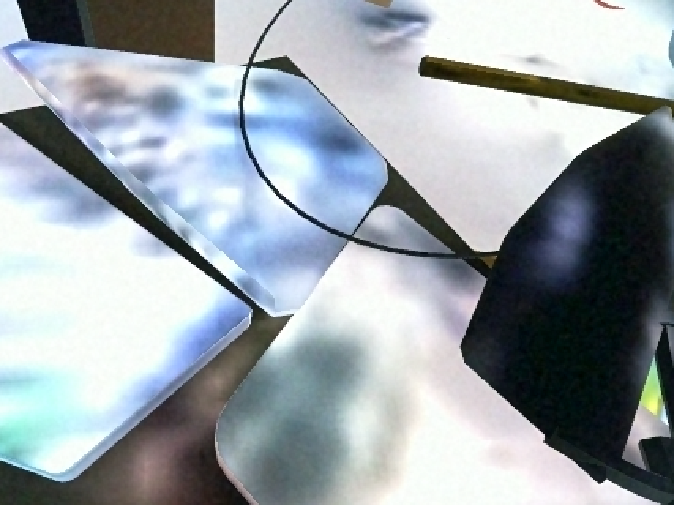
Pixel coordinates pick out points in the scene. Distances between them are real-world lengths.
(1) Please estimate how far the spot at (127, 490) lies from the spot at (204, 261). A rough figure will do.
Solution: 2 in
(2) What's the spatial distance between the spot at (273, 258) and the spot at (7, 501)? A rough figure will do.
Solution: 3 in
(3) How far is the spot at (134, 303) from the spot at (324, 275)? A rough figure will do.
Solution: 2 in
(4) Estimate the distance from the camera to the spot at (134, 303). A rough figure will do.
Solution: 4 in
